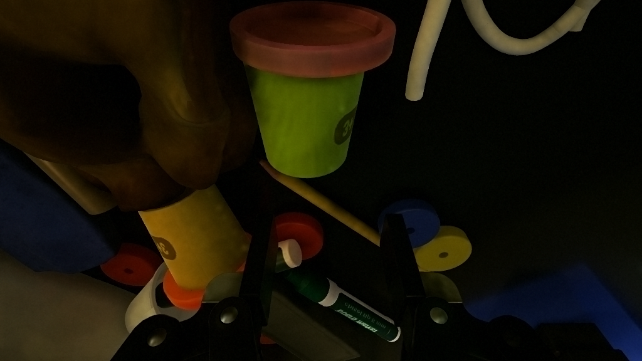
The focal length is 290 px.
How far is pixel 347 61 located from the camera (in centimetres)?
8.0

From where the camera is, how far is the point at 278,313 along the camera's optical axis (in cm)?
21.0

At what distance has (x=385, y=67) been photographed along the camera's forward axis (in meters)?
0.131

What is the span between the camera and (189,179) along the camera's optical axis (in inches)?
4.35

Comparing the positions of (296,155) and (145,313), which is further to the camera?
(145,313)

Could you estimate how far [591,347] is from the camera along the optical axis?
25.7 centimetres

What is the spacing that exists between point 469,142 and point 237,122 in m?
0.118

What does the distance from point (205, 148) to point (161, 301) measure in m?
0.150

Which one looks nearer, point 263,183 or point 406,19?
point 406,19

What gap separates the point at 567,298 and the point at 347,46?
0.977ft

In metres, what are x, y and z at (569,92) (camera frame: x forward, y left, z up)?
(0.139, -0.117, 0.042)

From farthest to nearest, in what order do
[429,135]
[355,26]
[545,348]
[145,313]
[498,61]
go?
1. [145,313]
2. [429,135]
3. [498,61]
4. [355,26]
5. [545,348]

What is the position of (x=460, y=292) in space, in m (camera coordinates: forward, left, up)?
(0.243, -0.115, -0.092)

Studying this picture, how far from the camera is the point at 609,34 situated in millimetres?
124

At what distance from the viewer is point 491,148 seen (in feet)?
0.518

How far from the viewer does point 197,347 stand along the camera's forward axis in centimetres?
8.3

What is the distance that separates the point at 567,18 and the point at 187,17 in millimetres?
136
